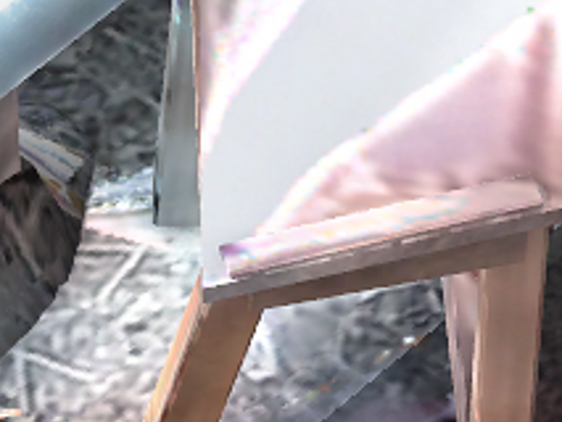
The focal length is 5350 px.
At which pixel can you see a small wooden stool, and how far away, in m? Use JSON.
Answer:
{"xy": [291, 46], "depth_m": 2.118}

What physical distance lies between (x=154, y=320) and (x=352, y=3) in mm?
276

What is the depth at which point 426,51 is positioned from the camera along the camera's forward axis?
2.117 metres

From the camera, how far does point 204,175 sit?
2.074 metres

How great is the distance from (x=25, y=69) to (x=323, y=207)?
0.251 meters

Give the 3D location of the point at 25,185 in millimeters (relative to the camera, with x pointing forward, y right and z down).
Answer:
(2345, -112, -11)

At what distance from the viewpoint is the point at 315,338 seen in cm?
235.5

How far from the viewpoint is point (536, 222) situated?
2.066m

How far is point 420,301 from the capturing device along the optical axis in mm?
2369

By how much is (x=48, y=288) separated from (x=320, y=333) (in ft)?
0.400

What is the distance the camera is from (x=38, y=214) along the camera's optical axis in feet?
7.723

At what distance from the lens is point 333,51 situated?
2.117m

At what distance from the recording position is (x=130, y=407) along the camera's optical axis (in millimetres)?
2329

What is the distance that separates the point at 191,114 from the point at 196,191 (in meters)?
0.053

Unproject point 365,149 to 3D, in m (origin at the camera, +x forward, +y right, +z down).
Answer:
(2.083, 0.033, -0.024)
